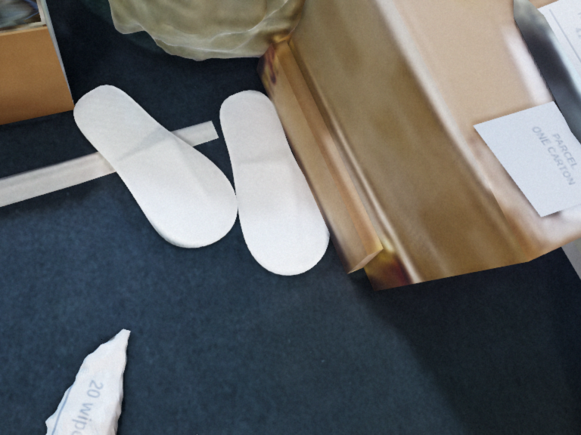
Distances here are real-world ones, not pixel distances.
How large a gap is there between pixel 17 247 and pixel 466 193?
52.9cm

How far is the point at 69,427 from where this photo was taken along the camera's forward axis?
2.011 feet

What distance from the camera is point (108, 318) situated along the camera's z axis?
2.233 feet

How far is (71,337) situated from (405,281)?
402mm

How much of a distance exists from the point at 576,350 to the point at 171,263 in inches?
21.90

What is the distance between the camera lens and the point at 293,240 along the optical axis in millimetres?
759

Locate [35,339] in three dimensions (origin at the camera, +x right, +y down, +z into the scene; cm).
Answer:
(-30.2, 14.5, 65.6)

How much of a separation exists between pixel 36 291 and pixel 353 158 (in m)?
0.419

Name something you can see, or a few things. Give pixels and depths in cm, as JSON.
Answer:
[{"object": "white slipper", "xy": [139, 156], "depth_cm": 75.6}, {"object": "crumpled white wrapper", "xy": [102, 394], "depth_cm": 62.9}]

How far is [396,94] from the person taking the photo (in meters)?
0.569

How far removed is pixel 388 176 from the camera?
0.632 m

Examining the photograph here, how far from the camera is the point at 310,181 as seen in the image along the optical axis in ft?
2.563

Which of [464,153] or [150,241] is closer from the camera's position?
[464,153]

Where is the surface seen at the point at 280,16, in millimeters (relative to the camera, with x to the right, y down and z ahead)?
(-13, -250, 704)

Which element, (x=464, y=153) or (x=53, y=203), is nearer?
(x=464, y=153)

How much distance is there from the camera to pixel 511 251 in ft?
1.580

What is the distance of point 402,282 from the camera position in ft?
2.221

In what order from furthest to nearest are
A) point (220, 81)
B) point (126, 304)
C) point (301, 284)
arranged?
1. point (220, 81)
2. point (301, 284)
3. point (126, 304)
